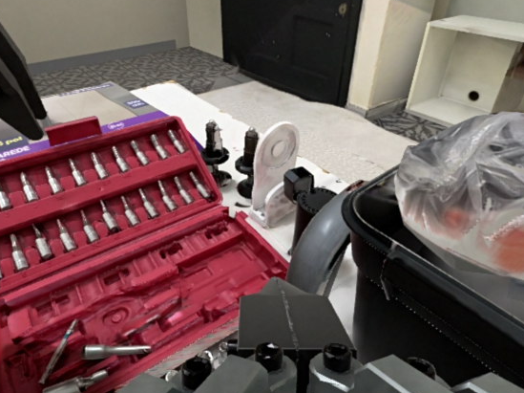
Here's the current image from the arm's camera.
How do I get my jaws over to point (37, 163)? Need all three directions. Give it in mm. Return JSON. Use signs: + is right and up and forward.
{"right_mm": -228, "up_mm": 34, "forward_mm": 241}

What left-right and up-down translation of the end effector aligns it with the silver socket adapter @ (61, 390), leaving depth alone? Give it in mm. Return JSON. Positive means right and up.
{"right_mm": -132, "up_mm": -107}

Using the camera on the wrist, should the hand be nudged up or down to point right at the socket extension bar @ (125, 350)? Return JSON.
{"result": "down"}

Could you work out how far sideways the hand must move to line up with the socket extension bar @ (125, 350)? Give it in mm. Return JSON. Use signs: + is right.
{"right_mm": -99}

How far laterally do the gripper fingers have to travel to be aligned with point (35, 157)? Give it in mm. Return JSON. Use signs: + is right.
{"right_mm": -226}

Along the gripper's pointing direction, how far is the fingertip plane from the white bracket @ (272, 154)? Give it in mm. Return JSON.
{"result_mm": 263}

